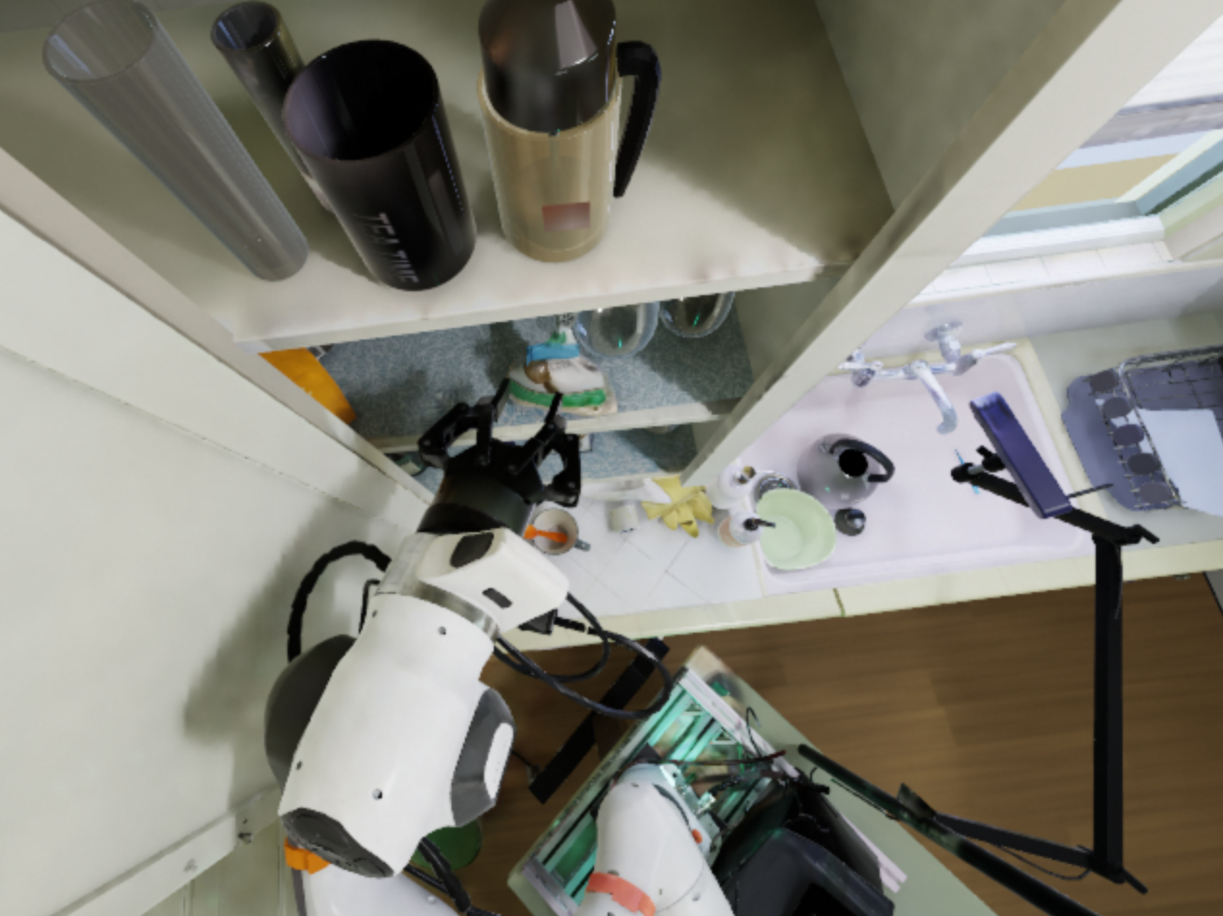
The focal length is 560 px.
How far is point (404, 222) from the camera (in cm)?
29.7
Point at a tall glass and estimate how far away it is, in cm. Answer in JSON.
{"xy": [110, 56], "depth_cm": 25.6}
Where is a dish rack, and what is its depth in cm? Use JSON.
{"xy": [1104, 386], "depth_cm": 116.9}
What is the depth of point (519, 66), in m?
0.238
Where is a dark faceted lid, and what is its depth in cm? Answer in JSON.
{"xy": [546, 56], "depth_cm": 23.5}
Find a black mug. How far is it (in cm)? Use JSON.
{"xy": [407, 151], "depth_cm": 26.0}
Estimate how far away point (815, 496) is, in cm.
139.1
